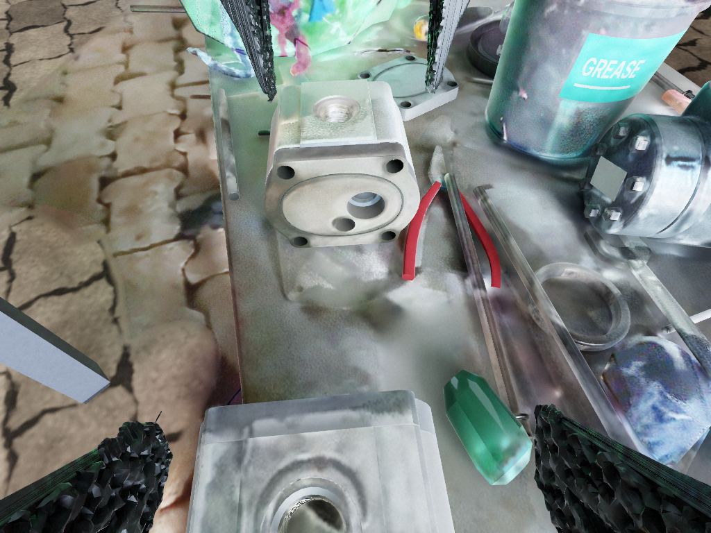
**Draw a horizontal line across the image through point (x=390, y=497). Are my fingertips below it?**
nope

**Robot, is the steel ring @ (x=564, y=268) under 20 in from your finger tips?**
yep

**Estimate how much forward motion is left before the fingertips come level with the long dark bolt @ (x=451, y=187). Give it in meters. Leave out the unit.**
0.229

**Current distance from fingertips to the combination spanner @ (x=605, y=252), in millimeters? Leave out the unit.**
256

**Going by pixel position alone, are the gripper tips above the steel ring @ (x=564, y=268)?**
nope

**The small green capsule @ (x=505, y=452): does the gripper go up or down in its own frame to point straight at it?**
down

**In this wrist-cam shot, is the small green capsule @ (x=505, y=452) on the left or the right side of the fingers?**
right

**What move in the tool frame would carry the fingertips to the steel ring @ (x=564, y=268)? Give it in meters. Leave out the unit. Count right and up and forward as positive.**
(+0.149, -0.018, +0.167)

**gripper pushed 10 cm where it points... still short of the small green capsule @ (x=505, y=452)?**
nope

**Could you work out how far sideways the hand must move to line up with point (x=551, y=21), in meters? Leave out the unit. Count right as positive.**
+0.143

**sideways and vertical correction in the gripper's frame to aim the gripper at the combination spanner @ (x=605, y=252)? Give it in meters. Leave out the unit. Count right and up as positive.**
(+0.183, -0.010)

